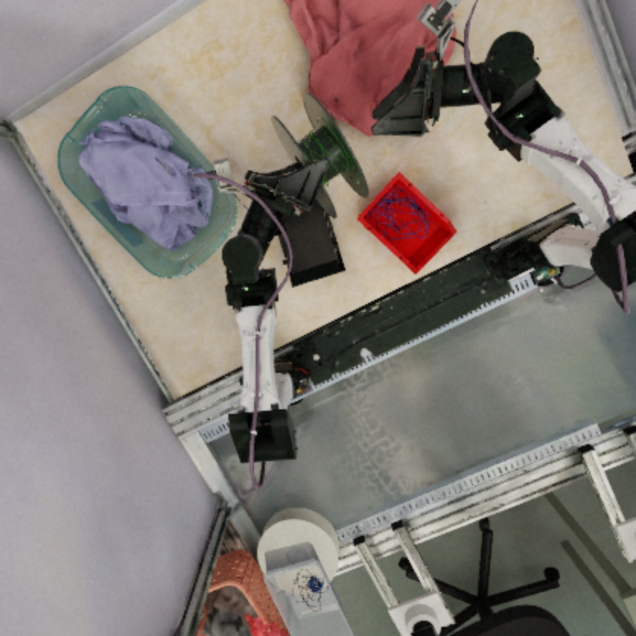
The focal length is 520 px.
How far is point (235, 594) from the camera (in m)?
1.280
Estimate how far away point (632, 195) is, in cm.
67.6
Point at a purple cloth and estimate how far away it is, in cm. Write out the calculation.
Position in the image: (131, 187)
Edge pixels: (112, 212), (173, 153)
Size in pixels = √((173 − 112)² + (212 − 153)²) = 85 px
True size ≈ 18.5 cm
Distance = focal length × true size ÷ size in pixels = 520 × 18.5 ÷ 85 = 113.2 cm
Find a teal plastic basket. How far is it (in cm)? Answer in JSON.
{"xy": [192, 256], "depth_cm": 116.8}
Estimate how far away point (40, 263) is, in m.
1.091
